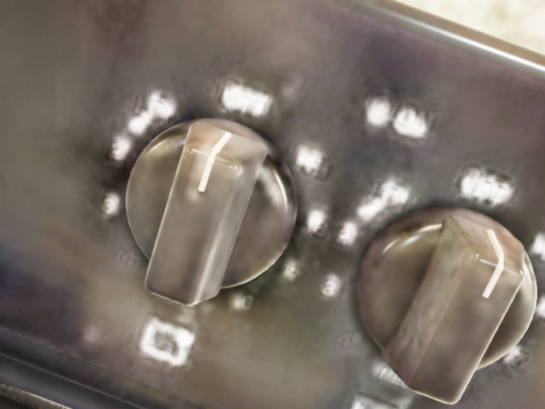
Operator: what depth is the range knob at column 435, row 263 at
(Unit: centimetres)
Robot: around 13.8 cm
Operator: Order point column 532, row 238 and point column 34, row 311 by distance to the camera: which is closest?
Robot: point column 532, row 238
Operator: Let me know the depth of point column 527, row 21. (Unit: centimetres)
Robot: around 21.1 cm
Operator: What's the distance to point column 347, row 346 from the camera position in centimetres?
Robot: around 16.4 cm
